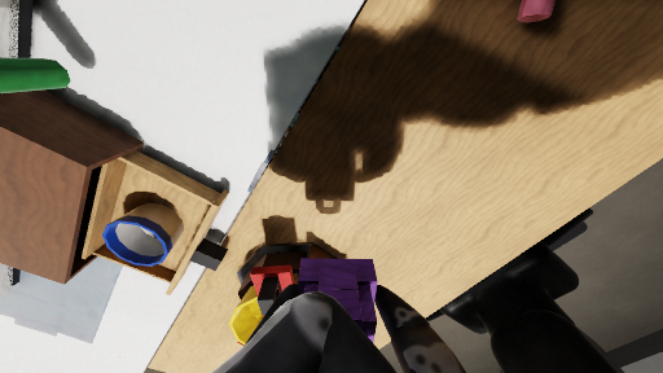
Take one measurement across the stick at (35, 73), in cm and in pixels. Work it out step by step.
Physical span ~ 1.7 cm
Opposite edges: (35, 58), (35, 90)
Span in the image = 90 - 58 = 32 px
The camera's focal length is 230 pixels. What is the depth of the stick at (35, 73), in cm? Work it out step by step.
Depth = focal length * physical span / span in the image = 230 * 1.7 / 32 = 12.2 cm
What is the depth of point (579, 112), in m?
0.171
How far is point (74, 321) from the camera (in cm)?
30.1
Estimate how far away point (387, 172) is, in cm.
19.6
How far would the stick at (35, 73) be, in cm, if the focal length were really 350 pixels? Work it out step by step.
Depth = focal length * physical span / span in the image = 350 * 1.7 / 32 = 18.6 cm
